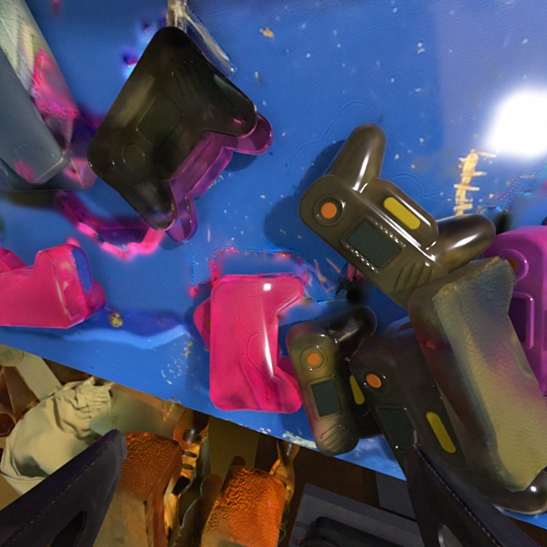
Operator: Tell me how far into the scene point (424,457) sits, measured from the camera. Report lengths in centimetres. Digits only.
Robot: 8.1
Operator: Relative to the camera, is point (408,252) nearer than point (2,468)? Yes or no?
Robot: Yes.
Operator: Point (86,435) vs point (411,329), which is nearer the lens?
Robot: point (411,329)
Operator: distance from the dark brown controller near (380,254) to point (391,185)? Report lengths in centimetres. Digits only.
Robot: 4.3
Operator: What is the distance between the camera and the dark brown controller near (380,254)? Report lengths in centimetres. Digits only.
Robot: 17.5
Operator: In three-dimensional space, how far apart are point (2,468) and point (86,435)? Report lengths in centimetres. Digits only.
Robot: 26.5
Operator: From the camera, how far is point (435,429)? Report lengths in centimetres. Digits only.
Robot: 16.2
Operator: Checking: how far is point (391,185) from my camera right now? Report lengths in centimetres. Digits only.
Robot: 16.8
